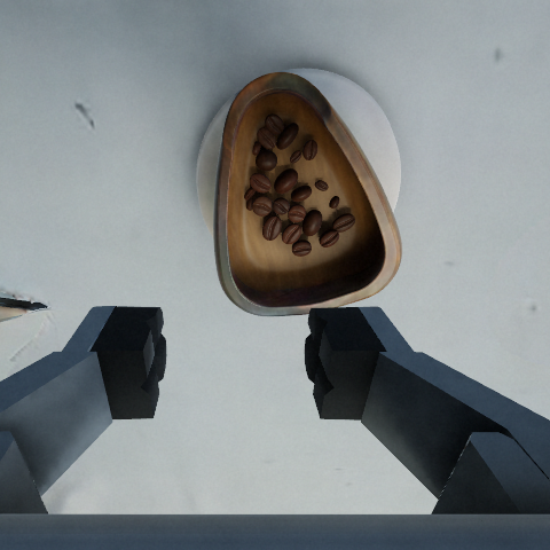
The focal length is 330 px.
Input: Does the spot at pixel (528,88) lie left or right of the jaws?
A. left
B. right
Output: B
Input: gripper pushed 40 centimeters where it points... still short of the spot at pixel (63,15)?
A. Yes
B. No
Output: B
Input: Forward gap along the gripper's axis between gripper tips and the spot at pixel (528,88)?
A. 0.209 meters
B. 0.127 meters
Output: B
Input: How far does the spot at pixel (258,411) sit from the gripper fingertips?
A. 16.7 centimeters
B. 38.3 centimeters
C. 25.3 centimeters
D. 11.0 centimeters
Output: C
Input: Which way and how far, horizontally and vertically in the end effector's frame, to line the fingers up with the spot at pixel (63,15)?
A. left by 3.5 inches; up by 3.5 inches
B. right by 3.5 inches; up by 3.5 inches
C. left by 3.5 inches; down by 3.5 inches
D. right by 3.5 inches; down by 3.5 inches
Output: A
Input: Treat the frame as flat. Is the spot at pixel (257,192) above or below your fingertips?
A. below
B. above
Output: B
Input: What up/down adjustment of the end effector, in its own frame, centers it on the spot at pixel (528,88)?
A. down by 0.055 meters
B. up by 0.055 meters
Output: B
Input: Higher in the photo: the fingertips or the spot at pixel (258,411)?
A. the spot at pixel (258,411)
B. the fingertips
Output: B
